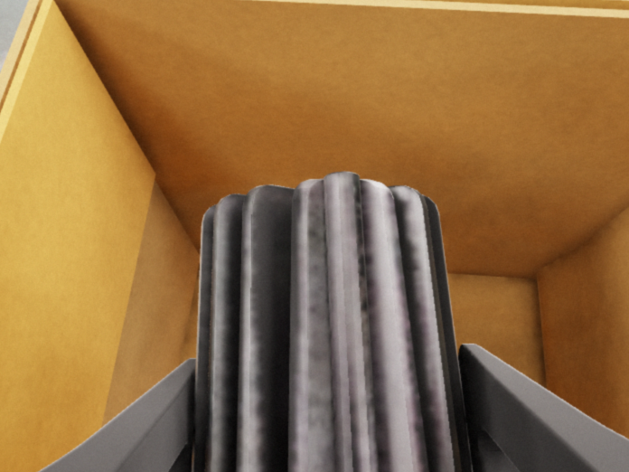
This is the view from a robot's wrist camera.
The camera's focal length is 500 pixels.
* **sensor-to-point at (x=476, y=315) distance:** 0.36 meters
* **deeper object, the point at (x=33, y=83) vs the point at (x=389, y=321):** the point at (x=33, y=83)
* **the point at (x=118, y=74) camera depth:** 0.19 meters
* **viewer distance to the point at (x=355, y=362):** 0.07 meters
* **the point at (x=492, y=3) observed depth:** 0.16 meters
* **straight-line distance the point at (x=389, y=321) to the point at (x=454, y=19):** 0.12 meters
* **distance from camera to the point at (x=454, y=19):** 0.16 meters
